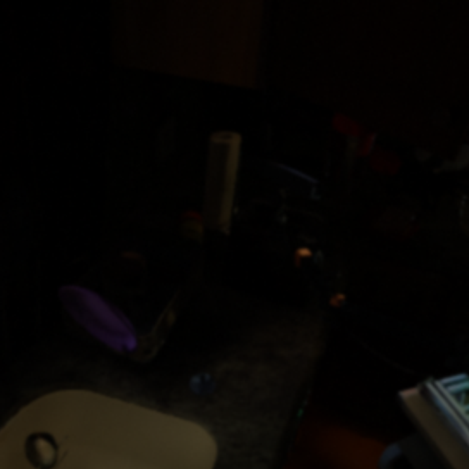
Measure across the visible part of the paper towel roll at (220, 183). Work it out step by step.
Actual size ≈ 28.1 cm
Edge pixels: (216, 229), (225, 131)
Size in pixels = √((225 − 216)² + (229 − 131)²) = 98 px
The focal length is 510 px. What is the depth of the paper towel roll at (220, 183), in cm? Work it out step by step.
Distance from the camera = focal length × actual size ÷ size in pixels = 510 × 28.1 ÷ 98 = 146.2 cm
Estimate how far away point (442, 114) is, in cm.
75.5
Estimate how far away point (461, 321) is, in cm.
156.5
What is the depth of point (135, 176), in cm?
147.6
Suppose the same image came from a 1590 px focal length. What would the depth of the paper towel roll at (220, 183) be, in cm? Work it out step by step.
Distance from the camera = focal length × actual size ÷ size in pixels = 1590 × 28.1 ÷ 98 = 455.9 cm
